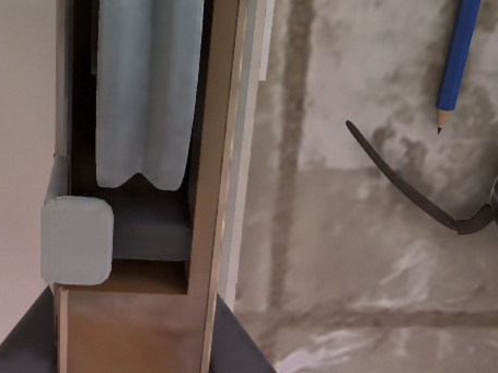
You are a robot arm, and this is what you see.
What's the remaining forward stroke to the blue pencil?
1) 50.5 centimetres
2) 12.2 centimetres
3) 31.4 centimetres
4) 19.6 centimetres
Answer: 4
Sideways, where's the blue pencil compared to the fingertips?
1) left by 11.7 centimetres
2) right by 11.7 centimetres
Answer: 2
